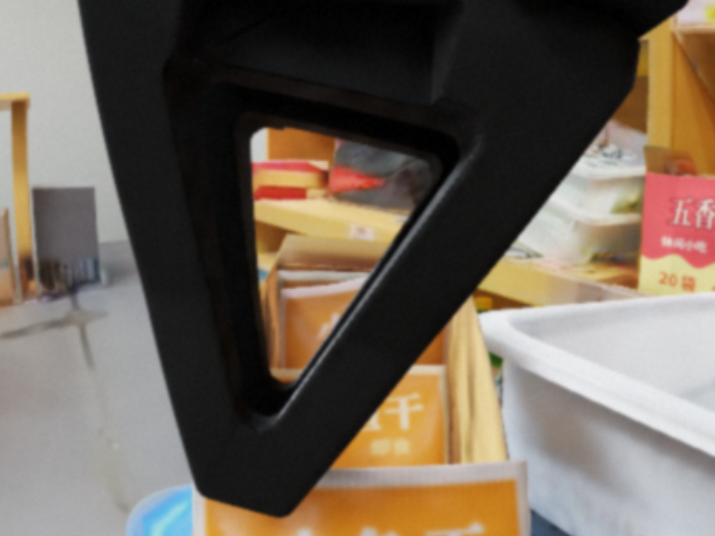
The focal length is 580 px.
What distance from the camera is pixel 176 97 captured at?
0.06m

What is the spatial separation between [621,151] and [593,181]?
273mm

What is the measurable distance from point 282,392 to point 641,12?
7.7 centimetres

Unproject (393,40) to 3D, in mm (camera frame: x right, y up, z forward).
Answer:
(4, 26, 62)

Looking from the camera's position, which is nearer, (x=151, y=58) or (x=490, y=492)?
(x=151, y=58)

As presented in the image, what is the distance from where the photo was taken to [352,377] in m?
0.07

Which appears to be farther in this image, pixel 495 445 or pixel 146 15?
pixel 495 445

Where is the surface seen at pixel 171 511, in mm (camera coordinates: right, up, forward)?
(-90, -117, 250)

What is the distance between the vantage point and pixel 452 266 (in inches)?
2.58

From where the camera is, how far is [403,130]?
3.69 inches

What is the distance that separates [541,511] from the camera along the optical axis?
22.0 cm

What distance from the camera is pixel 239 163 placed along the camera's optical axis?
3.82 inches

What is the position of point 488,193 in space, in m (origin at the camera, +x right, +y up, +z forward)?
(0.014, 0.008, 0.062)

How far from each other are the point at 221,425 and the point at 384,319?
0.03 m

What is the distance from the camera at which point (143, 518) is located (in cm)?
24.3

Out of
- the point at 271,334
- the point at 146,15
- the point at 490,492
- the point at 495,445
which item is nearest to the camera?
the point at 146,15

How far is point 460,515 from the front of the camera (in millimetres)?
94

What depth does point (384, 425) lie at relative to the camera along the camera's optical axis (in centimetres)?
18.4

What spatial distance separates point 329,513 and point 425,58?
0.243 feet

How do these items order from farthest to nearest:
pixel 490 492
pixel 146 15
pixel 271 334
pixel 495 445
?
pixel 271 334, pixel 495 445, pixel 490 492, pixel 146 15

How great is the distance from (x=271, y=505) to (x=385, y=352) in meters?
0.03

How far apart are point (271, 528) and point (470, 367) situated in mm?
101
